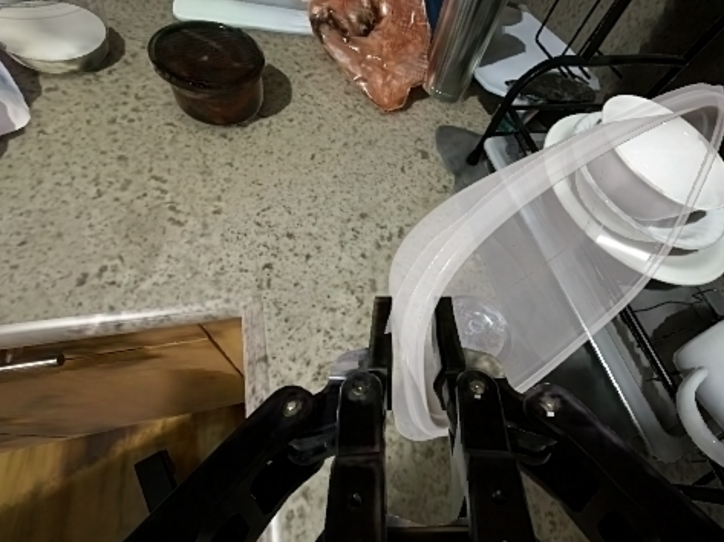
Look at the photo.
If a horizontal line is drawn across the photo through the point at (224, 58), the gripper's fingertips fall below it.
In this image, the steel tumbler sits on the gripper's right.
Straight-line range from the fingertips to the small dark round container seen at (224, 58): 37.3 cm.
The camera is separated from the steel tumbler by 42.6 cm.
